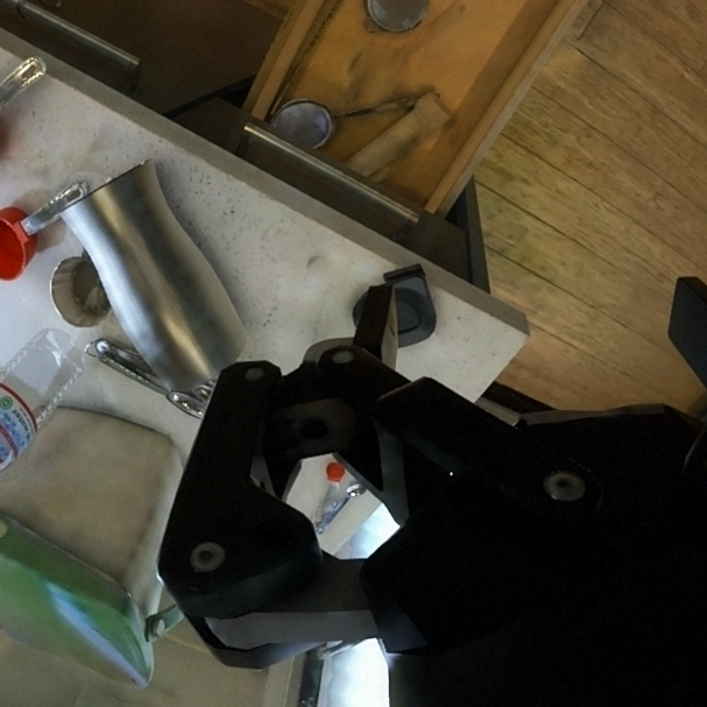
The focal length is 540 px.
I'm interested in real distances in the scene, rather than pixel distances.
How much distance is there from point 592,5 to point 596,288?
0.754 metres

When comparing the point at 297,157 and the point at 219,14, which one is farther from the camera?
the point at 219,14

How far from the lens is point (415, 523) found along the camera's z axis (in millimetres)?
78

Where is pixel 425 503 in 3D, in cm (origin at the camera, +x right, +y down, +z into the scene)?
(1.1, 2.4, 8.4)

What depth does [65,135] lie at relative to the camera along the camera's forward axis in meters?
0.375

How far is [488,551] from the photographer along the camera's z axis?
7.0 centimetres

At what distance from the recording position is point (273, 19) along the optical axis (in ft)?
3.128

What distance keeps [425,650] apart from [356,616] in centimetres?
1.9

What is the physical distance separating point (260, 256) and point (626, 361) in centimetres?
140.8

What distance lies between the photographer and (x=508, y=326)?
0.415 m

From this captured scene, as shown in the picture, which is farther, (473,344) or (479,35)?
(479,35)

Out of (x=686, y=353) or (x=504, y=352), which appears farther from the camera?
(x=504, y=352)

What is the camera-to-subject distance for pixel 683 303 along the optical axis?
0.136 metres

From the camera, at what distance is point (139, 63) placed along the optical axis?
15.83 inches

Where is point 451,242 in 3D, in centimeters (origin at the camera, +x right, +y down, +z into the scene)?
(9.9, -11.2, 53.1)

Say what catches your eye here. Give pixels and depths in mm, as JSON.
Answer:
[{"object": "silver metal container", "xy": [188, 310], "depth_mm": 368}, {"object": "kitchen cabinet drawers", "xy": [506, 13], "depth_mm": 513}, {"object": "red measuring cup", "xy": [0, 240], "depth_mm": 438}, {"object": "small strainer", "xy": [405, 12], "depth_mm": 513}]

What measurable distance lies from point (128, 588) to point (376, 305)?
15.91 inches

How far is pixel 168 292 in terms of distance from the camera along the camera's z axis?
1.175 feet
